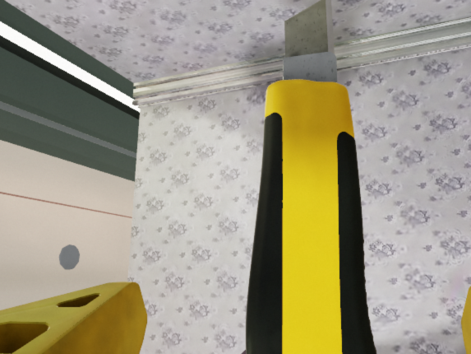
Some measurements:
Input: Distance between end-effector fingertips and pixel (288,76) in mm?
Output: 84 mm.
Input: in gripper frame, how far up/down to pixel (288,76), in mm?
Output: Up by 29 mm.
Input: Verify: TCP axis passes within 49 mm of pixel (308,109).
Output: Yes.
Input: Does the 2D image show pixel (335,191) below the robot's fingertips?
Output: No.
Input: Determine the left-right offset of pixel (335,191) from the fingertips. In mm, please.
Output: Right by 10 mm.
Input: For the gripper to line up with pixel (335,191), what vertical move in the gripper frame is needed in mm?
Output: Up by 3 mm.
